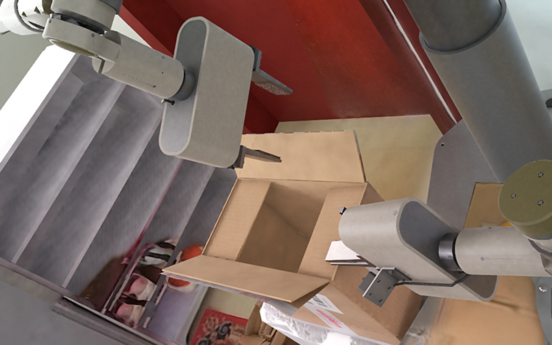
Operator: The spot at (533, 214) is how far from the camera? I need it in mm. Just the number.
Robot: 349
Operator: I'm wondering how far the spot at (219, 34) is from the spot at (229, 218). I need it in mm. Just the number.
Robot: 320
Operator: Identify the one closer to the camera: the spot at (46, 29) or the spot at (229, 218).
Robot: spot at (46, 29)
Operator: What is the distance between the camera and the spot at (365, 289)? I need it in mm. Just the number.
Robot: 553
Operator: How far away from the viewer does the spot at (219, 34) sit? I need it in mm. Just the number.
Robot: 577
